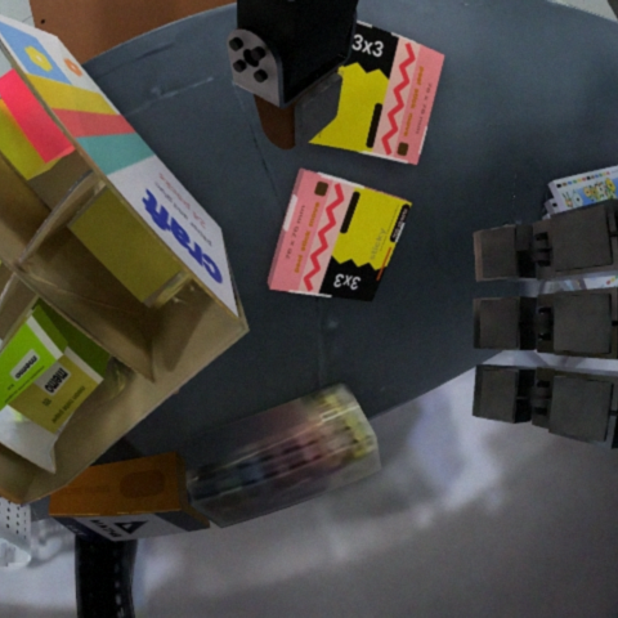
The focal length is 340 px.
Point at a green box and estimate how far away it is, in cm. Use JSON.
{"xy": [31, 341], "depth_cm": 11.7}
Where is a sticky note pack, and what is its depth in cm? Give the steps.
Location: (341, 254)
Endpoints: (322, 296), (356, 182)
Size in the image = √((356 - 322)² + (296 - 182)²) = 119 px
Actual size ≈ 7.9 cm
Depth = focal length × actual size / size in the image = 340 × 7.9 / 119 = 22.6 cm
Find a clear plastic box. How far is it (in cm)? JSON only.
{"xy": [267, 444], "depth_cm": 26.0}
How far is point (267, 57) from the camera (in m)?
0.07
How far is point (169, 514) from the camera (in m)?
0.24
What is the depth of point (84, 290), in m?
0.14
